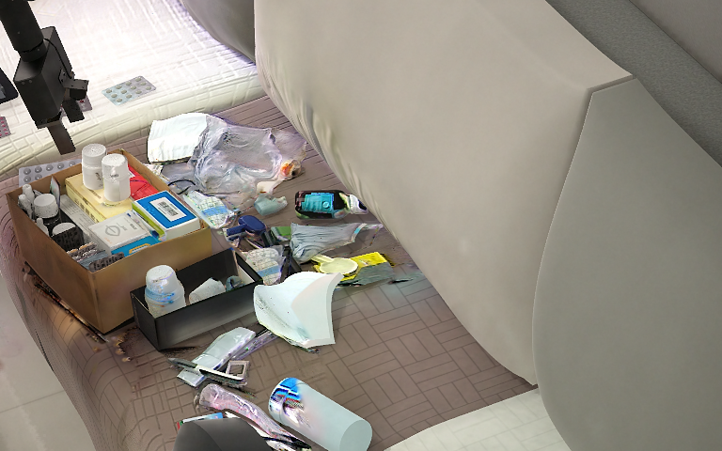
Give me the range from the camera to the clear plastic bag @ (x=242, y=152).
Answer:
Maybe 424 cm.
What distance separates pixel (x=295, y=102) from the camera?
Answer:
I'd estimate 417 cm.
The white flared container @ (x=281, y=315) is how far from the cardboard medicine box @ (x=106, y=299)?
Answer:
Best guess: 25 cm.
